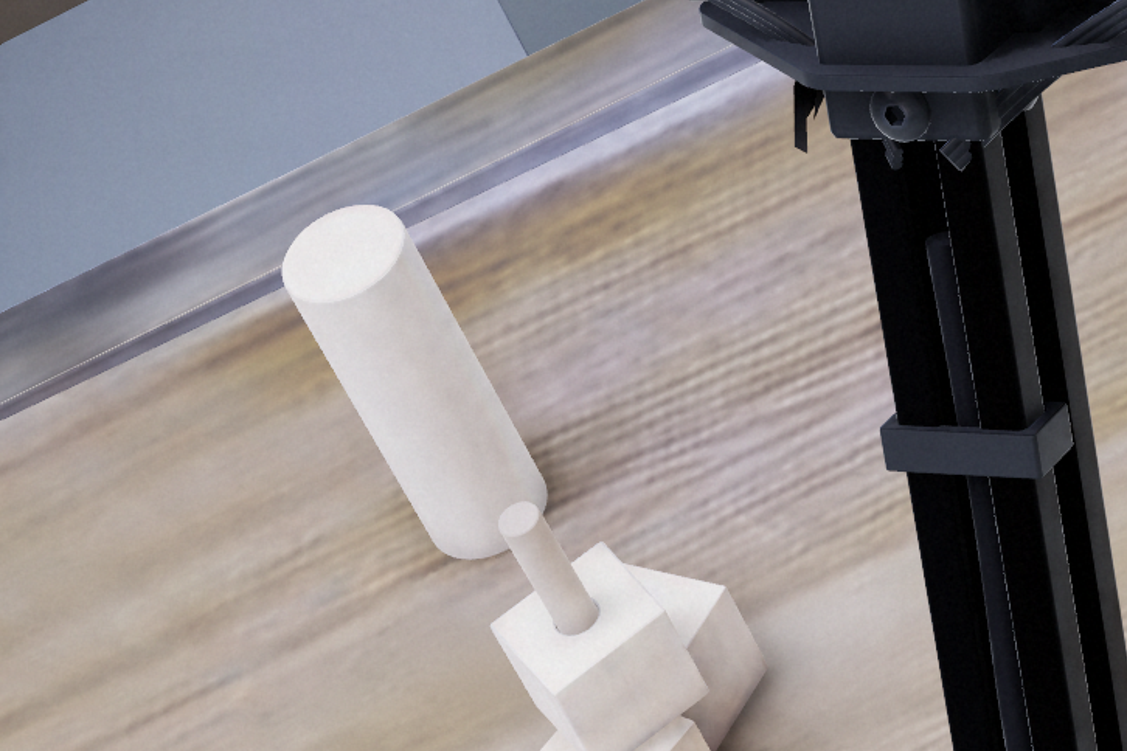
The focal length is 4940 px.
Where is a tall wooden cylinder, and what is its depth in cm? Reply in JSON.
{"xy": [432, 416], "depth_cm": 111.2}
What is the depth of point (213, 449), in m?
1.202
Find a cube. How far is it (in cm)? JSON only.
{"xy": [599, 695], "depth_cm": 103.7}
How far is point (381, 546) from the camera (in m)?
1.160
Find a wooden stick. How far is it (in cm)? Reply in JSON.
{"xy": [548, 571], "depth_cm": 102.4}
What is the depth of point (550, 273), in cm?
120.4
